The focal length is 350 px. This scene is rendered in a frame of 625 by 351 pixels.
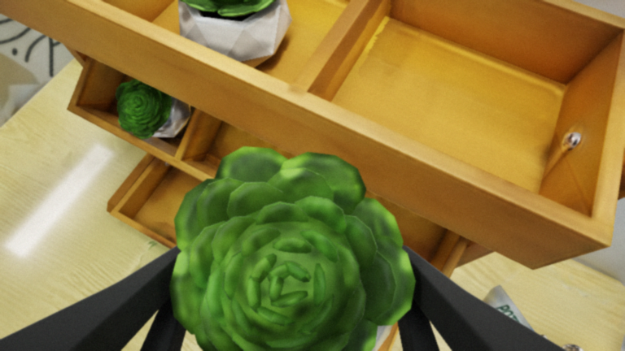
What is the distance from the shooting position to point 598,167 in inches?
5.64

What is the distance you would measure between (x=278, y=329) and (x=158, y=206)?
51.6 centimetres

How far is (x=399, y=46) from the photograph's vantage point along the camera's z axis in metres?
0.226

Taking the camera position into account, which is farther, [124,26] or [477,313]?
[124,26]

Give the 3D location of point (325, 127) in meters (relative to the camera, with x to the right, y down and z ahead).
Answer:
(0.006, -0.022, 0.154)

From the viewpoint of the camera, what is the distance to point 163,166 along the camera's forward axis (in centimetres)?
54.4

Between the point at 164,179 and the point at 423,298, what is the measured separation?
541mm

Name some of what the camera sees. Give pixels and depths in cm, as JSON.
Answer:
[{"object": "green succulent", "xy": [312, 283], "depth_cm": 8.1}]

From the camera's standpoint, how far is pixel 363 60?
22.0 centimetres

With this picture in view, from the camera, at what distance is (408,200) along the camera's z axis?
0.172 m

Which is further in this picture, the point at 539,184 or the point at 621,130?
the point at 539,184

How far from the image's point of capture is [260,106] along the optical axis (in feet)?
0.545

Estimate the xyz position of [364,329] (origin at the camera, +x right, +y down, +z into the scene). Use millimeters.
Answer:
(14, 41, 92)

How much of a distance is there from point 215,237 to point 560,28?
0.715 ft

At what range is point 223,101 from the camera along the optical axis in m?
0.180

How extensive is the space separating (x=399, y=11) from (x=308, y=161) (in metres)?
0.181

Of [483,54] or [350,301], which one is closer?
[350,301]

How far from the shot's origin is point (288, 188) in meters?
0.092
